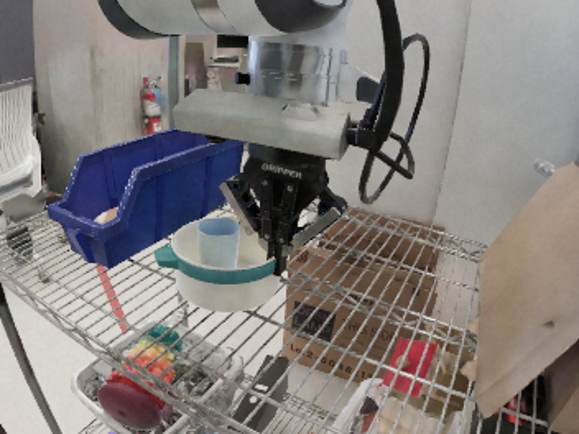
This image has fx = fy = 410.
the rainbow coloured toy at (x=124, y=400) vs the spot at pixel (x=132, y=336) farther = spot at pixel (x=132, y=336)
camera depth of the spot at pixel (x=349, y=97) (centimetres) = 34.3
depth order the spot at pixel (x=476, y=184) vs the spot at pixel (x=403, y=369) - farther = spot at pixel (x=476, y=184)
range the rainbow coloured toy at (x=124, y=400) to the spot at pixel (x=543, y=91) (centimetres) = 137.3
